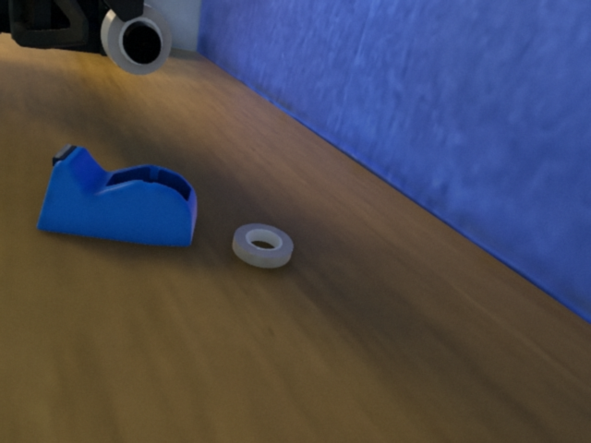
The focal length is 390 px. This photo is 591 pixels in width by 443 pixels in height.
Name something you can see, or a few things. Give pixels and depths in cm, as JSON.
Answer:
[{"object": "blue tape dispenser", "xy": [113, 214], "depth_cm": 27.6}, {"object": "black spindle", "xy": [144, 48], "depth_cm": 25.6}, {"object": "white tape roll", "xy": [118, 56], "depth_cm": 25.5}]

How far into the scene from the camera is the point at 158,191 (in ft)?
0.912

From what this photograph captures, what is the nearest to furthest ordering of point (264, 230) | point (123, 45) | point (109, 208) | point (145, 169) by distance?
point (123, 45)
point (109, 208)
point (145, 169)
point (264, 230)

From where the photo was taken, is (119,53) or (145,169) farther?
(145,169)

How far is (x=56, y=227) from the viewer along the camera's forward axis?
272 millimetres

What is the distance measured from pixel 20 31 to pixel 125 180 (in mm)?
130

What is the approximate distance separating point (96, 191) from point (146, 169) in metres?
0.040

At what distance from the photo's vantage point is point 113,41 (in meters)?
0.247

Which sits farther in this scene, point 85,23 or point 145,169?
point 145,169

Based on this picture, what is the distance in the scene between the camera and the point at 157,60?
0.275 meters

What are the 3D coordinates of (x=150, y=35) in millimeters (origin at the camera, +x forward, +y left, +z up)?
(258, 96, 124)

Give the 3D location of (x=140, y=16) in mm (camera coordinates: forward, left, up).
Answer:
(250, 100, 133)

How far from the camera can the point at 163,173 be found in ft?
0.993

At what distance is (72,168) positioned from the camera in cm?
26.6

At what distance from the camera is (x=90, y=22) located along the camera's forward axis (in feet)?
1.126

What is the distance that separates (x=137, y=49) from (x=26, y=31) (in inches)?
3.94

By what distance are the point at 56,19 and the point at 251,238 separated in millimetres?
246

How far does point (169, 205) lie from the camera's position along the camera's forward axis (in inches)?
11.13
